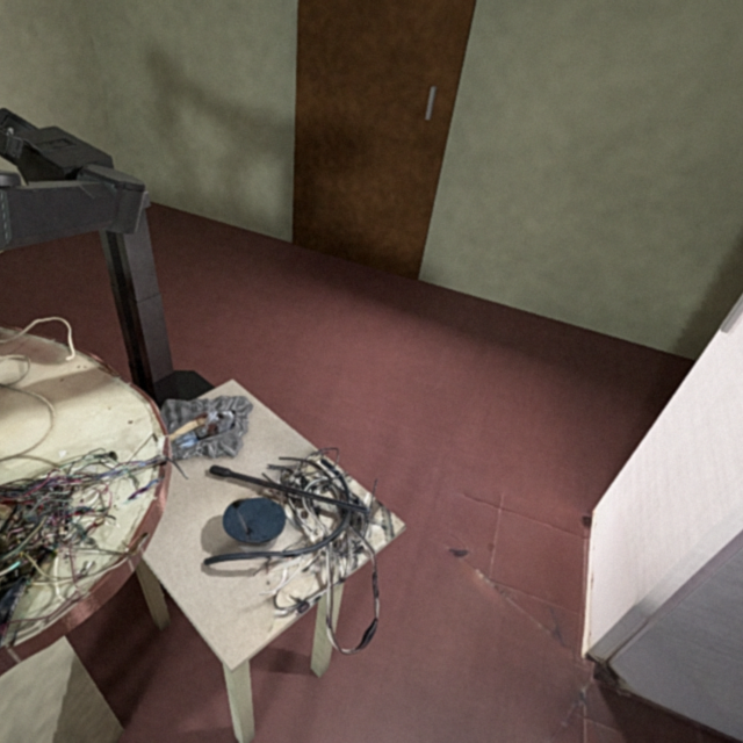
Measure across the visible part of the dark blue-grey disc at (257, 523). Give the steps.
Physical size ~ 11.4 cm
Edges: (223, 526), (285, 522)
Size in the image = sqrt((285 - 223)**2 + (526 - 522)**2) = 62 px
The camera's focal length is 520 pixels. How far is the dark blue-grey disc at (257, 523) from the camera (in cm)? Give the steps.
Depth = focal length * physical size / size in the image = 520 * 11.4 / 62 = 95.6 cm
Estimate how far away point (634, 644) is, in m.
1.41
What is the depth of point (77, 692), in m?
1.14
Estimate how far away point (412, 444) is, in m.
2.30
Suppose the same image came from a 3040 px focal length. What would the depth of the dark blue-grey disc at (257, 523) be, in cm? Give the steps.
Depth = focal length * physical size / size in the image = 3040 * 11.4 / 62 = 559.0 cm
